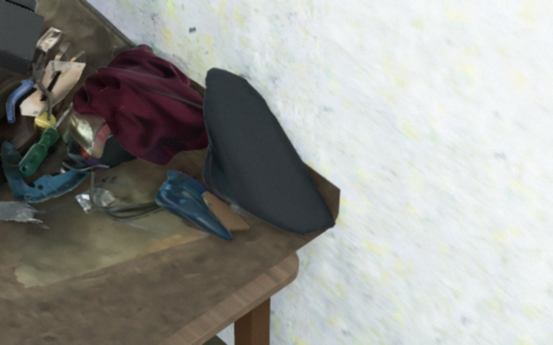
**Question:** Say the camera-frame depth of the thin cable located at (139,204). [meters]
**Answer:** The camera sees the thin cable located at (139,204) at a depth of 2.42m.

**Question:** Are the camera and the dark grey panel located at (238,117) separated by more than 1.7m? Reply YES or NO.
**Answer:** YES

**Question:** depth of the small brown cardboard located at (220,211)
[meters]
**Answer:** The camera is separated from the small brown cardboard located at (220,211) by 2.40m.

